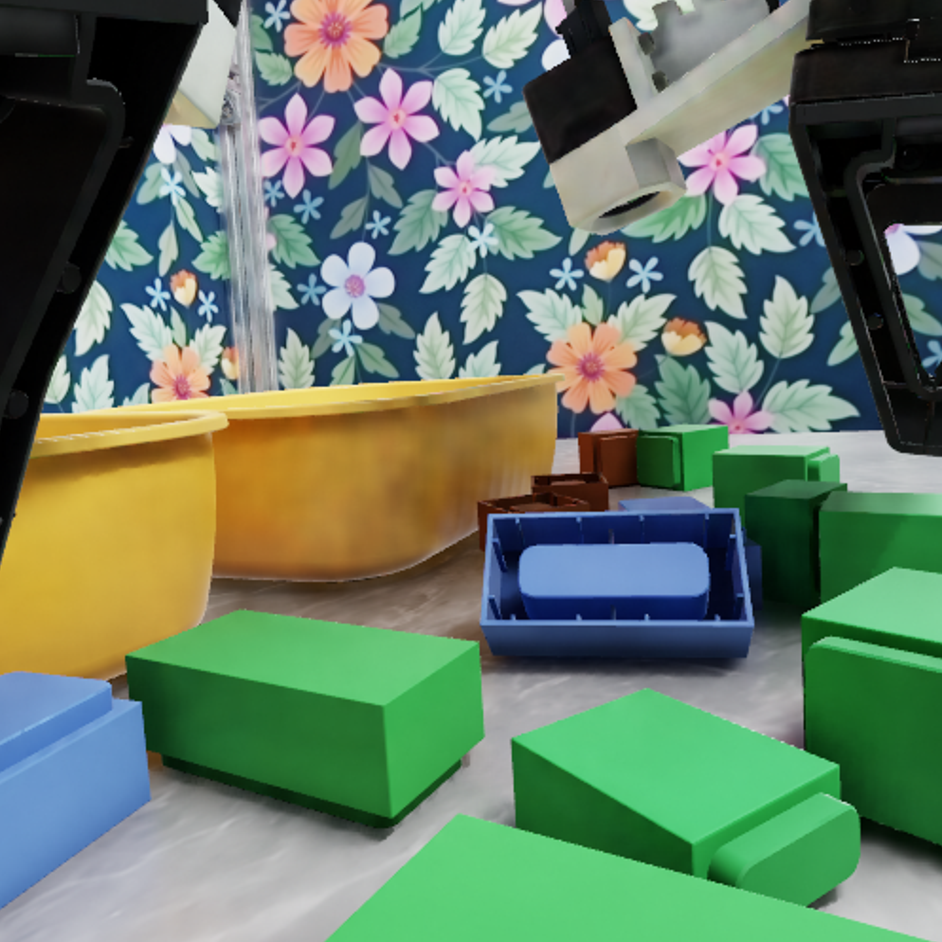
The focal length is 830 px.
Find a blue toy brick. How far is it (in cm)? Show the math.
Position in the image: (673, 590)
Edges: (483, 582), (748, 582)
Size in the image = 748 − 483 = 265 px
Real size ≈ 6.5 cm
Depth = focal length × real size ÷ size in the image = 830 × 6.5 ÷ 265 = 20.4 cm
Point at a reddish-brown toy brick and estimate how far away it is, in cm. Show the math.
Position in the image: (620, 471)
Edges: (580, 460), (636, 457)
Size in the image = √((636 − 580)² + (460 − 457)²) = 56 px
Real size ≈ 3.2 cm
Depth = focal length × real size ÷ size in the image = 830 × 3.2 ÷ 56 = 47.4 cm
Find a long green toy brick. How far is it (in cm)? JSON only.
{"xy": [275, 690], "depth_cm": 14.6}
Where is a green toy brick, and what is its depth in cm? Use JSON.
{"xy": [664, 465], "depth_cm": 44.6}
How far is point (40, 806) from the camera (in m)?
0.133
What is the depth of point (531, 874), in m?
0.088
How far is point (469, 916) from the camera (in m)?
0.082
